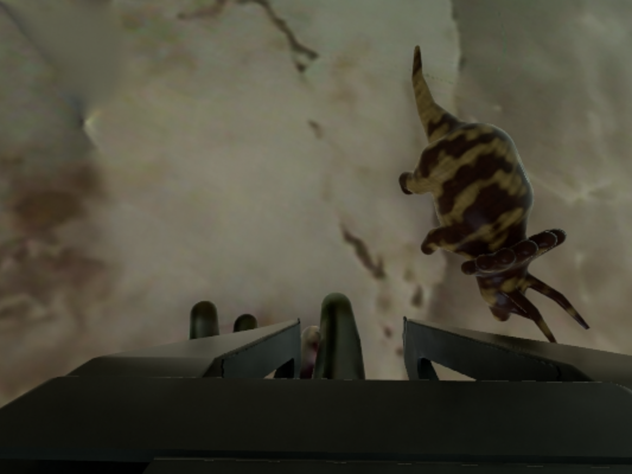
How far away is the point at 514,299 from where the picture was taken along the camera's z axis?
4.06 inches

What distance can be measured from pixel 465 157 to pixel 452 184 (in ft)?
0.039

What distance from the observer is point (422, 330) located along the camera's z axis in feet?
0.256

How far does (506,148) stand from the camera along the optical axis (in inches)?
3.90

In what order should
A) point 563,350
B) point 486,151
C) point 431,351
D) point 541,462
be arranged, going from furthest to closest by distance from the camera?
point 486,151
point 431,351
point 563,350
point 541,462

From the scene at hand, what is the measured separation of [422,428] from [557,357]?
0.100 feet

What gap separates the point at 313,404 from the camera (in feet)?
0.081

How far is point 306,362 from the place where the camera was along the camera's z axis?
111 millimetres

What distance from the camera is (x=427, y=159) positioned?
110 mm

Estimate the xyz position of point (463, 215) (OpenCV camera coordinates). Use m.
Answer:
(0.064, -0.009, 0.106)

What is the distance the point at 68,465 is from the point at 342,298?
8.3 centimetres

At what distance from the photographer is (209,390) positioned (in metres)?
0.027

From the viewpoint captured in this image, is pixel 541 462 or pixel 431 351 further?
pixel 431 351

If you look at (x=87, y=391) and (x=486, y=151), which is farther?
(x=486, y=151)

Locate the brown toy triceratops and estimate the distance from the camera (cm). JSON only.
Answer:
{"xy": [496, 254], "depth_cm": 9.6}

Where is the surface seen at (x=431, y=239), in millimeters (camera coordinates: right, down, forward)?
(59, 2, 126)

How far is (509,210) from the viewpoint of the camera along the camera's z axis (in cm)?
9.7
